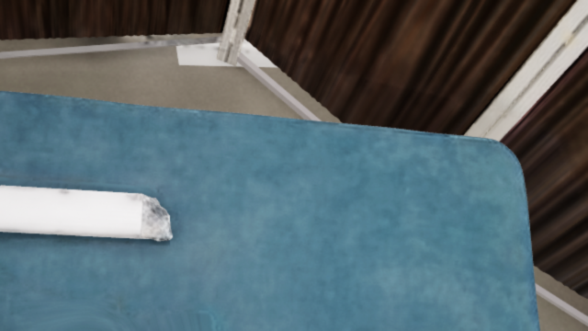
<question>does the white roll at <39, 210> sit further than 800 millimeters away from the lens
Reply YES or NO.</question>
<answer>YES</answer>
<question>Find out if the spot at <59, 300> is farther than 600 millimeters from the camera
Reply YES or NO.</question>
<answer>YES</answer>
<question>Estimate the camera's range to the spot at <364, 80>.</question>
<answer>1777 millimeters</answer>
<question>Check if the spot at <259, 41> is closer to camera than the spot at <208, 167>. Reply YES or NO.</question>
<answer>NO</answer>
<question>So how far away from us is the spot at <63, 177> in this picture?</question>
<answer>1131 millimeters</answer>
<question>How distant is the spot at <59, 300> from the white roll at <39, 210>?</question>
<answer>108 millimeters</answer>
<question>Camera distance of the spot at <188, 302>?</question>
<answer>1100 millimeters</answer>
